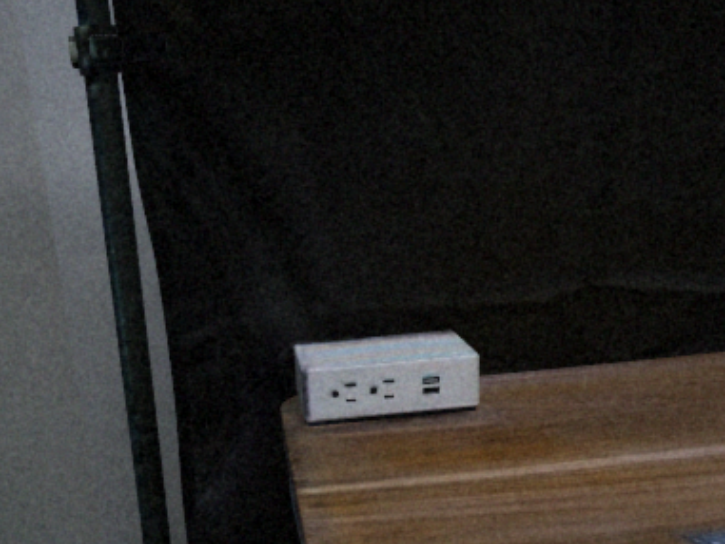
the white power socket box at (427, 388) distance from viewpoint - 597 mm
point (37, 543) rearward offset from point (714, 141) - 717 mm
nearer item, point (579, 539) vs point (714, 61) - point (579, 539)
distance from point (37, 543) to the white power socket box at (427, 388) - 1109 mm
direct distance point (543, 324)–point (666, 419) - 137 mm
